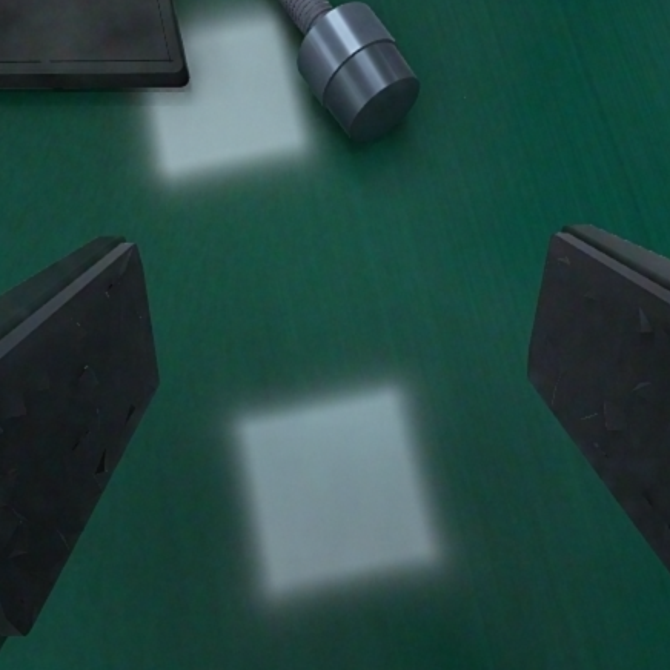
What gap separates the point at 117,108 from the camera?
0.19m

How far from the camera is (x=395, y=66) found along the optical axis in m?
0.17

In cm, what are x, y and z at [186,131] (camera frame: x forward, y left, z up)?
(19.4, 5.8, 7.9)

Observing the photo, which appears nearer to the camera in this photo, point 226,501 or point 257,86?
point 226,501

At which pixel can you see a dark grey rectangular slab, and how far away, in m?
(34,28), 0.188 m

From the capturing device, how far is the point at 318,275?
0.19m

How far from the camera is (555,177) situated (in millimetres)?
194

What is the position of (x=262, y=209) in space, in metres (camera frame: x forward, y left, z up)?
(0.189, 0.028, 0.047)

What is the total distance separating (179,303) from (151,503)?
69 mm

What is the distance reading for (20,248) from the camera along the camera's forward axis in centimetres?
18.5

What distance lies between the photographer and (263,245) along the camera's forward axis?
187mm

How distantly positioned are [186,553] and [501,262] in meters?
0.15

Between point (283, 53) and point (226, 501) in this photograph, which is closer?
point (226, 501)

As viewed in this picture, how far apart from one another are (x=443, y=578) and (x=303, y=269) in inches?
4.45

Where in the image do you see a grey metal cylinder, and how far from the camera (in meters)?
[337,56], 0.166 meters

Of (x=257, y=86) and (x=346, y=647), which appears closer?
(x=346, y=647)

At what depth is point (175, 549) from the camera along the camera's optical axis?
0.17 meters

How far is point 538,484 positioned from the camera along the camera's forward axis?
0.579ft

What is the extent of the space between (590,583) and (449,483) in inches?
2.08
